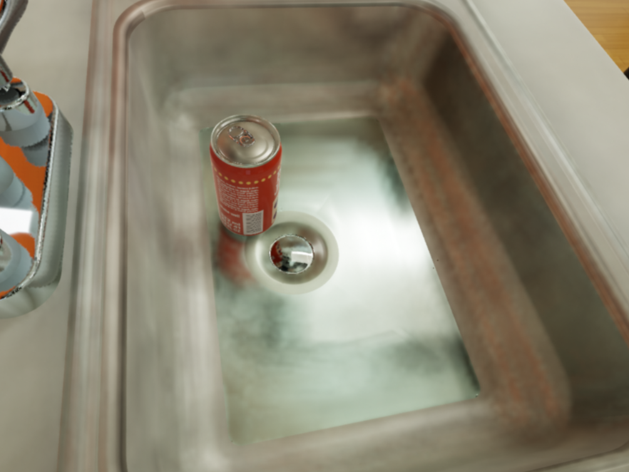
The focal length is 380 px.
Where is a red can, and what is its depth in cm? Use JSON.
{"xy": [253, 163], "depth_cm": 28.7}
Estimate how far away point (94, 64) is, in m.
0.300
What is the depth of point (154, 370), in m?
0.268
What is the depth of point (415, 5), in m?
0.392
